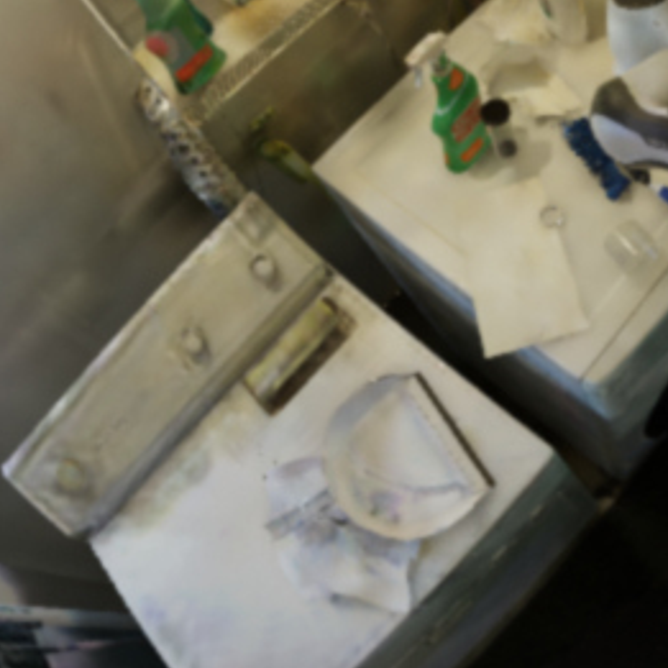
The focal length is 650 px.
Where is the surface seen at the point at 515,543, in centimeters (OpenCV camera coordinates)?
(29.6, 38.4, 110.0)

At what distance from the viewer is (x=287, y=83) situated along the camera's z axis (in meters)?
1.404

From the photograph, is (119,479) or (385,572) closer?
(385,572)

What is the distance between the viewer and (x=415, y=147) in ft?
3.664

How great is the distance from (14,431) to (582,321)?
4.556 ft

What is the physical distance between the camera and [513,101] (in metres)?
1.062

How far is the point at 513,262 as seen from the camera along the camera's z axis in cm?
95.7

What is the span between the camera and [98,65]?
3.674ft

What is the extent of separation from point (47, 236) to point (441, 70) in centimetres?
89.4

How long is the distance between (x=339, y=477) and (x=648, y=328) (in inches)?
20.27

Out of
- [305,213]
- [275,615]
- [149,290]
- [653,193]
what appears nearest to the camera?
[653,193]

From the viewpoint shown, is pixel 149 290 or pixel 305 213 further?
pixel 305 213

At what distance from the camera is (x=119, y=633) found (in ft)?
5.136

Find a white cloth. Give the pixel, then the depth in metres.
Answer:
[500, 236], 0.981 metres

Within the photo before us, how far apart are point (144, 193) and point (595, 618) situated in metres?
1.541

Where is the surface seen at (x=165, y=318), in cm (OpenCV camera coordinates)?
(-29.6, -1.6, 113.5)

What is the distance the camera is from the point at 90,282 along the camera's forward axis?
4.721 ft

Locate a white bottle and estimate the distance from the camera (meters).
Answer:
[564, 31], 1.023 meters

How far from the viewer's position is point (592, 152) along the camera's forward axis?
3.042 feet

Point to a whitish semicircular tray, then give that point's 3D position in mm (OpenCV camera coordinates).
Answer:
[436,461], at (147, 198, 987)
